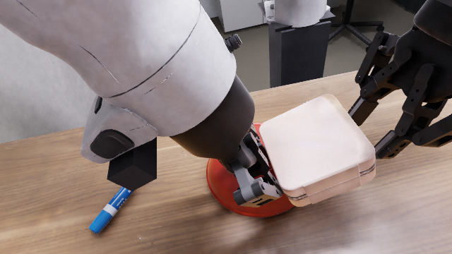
The breadth of the pale pink box is about 97 mm.
Seen from the camera, the pale pink box lies at a depth of 265 mm.
